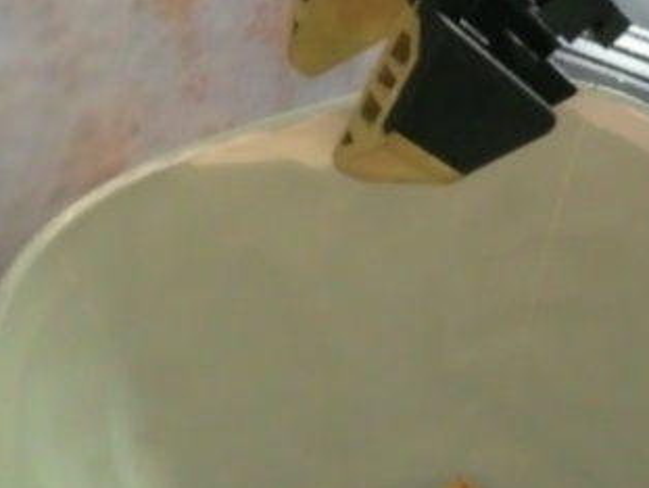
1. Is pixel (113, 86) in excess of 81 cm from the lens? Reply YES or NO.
NO
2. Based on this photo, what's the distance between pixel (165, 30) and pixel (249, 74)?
8.5 cm
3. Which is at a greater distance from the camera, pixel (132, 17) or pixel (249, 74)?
pixel (249, 74)
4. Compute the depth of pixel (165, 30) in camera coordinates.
39.5 cm
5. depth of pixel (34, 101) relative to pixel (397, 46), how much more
10.5 cm
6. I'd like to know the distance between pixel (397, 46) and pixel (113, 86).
18.4 cm
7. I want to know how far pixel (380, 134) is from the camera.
24.4 cm
